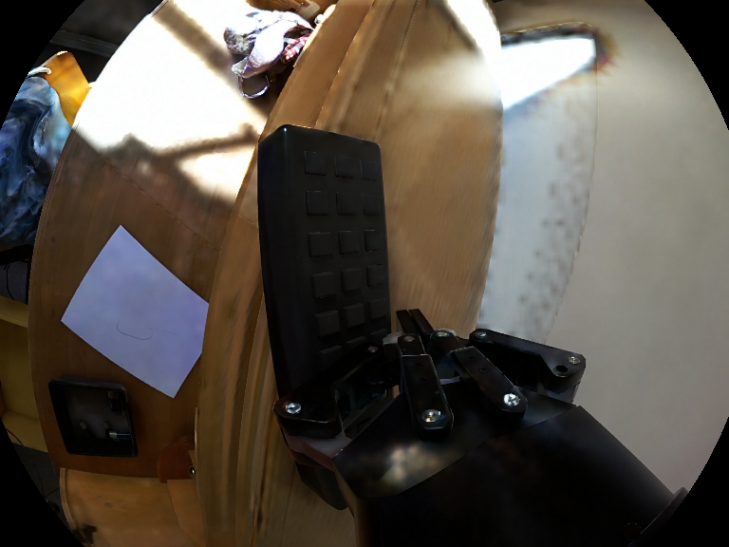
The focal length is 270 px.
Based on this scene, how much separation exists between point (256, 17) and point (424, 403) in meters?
0.686

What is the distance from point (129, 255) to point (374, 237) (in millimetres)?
470

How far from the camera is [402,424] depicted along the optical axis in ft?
0.241

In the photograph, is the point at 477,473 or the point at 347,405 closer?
the point at 477,473

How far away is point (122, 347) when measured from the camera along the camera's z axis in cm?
34.3

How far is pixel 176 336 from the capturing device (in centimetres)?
41.9

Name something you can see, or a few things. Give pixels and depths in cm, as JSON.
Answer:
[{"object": "black tray", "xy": [96, 403], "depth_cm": 29.1}, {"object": "black remote control", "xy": [336, 221], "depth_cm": 11.4}]

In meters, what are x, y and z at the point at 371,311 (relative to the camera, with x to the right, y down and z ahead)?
(0.003, 0.019, 0.130)

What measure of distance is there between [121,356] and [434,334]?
0.546m

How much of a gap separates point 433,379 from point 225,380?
5.58 inches

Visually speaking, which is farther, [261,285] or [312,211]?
[261,285]

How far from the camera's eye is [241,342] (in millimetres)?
159

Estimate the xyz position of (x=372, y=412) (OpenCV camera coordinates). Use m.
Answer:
(0.005, 0.079, 0.139)

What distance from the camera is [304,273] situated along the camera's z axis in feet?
0.348

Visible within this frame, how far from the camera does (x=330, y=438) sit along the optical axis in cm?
7.5

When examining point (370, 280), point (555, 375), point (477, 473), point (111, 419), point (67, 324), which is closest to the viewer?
point (477, 473)

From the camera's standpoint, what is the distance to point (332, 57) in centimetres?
17.3

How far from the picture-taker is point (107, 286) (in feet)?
1.048
